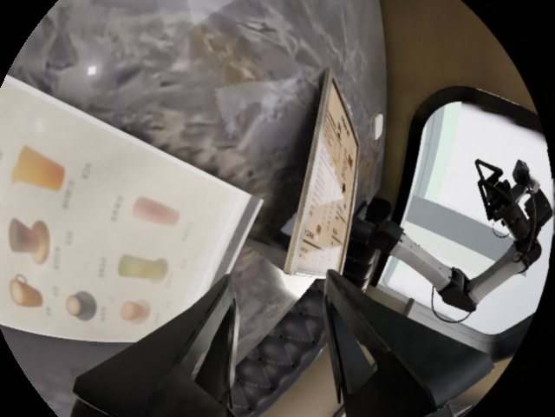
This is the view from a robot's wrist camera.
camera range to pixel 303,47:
21.8 cm
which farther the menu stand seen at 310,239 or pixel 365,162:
pixel 365,162
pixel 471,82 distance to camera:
30.0 cm
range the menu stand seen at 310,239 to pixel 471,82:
59.8 cm
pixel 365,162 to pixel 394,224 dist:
19.1 cm
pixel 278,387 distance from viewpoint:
78.5 cm
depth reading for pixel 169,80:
13.2 cm
